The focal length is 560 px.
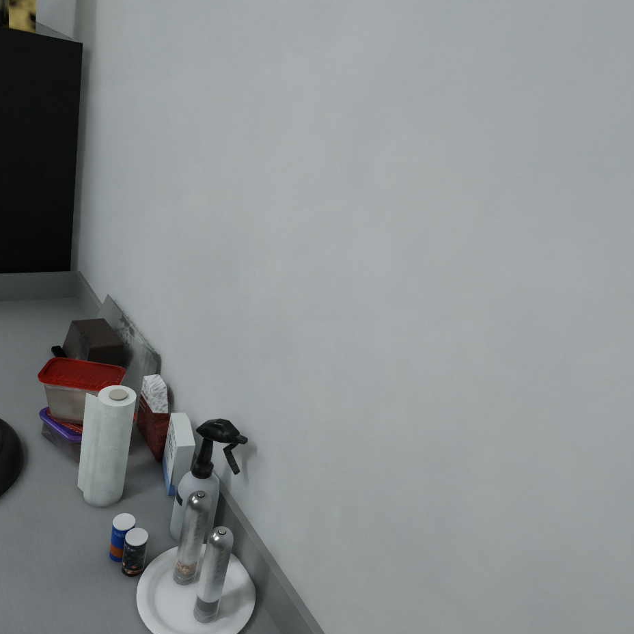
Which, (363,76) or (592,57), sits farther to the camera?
(363,76)

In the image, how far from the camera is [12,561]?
42.87 inches

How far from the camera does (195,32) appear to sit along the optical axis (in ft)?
3.917

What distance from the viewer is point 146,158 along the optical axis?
146.6 centimetres

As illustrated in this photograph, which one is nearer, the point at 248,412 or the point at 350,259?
the point at 350,259

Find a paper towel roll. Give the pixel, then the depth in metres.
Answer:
(105,438), 1.170 metres

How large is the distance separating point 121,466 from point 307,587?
1.576 ft

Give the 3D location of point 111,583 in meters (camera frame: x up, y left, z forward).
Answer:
(-0.511, 0.394, 1.095)

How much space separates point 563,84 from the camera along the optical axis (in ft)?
1.873

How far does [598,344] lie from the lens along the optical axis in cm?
56.7

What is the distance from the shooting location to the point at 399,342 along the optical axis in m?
0.790

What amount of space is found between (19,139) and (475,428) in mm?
1685

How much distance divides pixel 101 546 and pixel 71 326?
2.270 feet

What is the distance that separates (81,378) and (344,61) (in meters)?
0.924

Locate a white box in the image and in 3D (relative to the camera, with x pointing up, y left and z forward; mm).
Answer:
(182, 434), at (-265, 302, 1273)

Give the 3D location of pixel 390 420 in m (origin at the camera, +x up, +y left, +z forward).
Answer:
(-0.150, -0.106, 0.818)

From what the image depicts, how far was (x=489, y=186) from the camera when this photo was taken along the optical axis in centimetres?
65.1

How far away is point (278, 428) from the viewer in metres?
1.061

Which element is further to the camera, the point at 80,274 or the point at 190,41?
the point at 80,274
